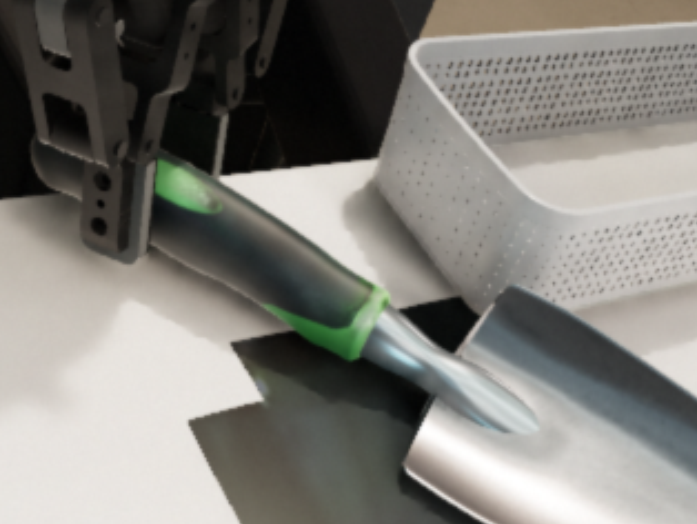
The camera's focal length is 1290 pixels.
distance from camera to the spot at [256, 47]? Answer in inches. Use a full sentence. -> Looking through the camera, the spot at [256, 47] is about 17.2 in away.
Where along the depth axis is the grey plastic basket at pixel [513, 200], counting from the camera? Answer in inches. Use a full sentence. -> Looking through the camera, the grey plastic basket at pixel [513, 200] is about 16.9 in away.
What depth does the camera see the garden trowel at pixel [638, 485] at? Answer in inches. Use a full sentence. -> The garden trowel at pixel [638, 485] is at a depth of 16.2 in.
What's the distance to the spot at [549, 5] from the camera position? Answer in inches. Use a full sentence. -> The photo places the spot at [549, 5] at a depth of 93.8 in.
